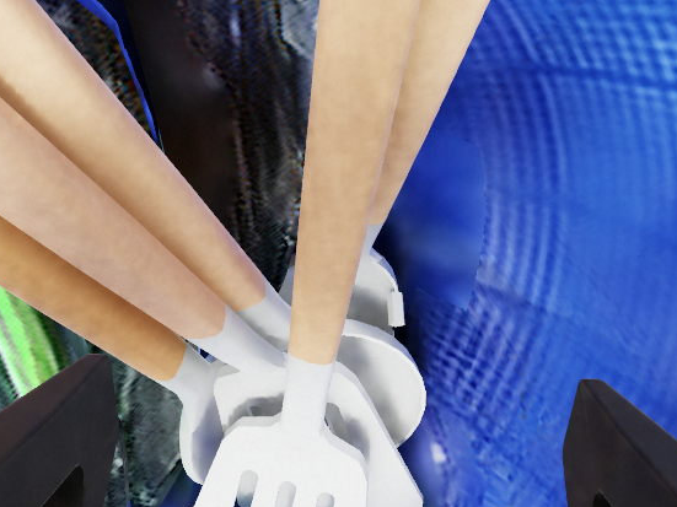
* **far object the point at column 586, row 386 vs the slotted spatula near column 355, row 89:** the slotted spatula near column 355, row 89
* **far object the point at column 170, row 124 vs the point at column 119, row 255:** the point at column 170, row 124
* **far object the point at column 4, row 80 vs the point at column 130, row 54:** the point at column 130, row 54
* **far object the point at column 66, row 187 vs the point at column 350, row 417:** the point at column 350, row 417
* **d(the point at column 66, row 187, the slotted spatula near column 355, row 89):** 0.056 metres
